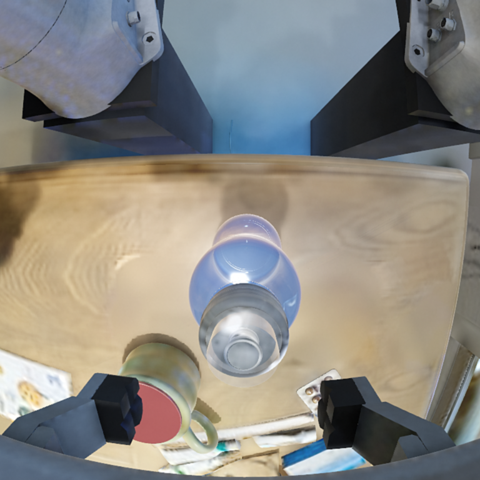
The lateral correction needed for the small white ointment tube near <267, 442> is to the right.
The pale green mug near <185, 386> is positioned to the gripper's left.
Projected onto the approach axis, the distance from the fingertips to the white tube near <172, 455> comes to twenty-five centimetres.
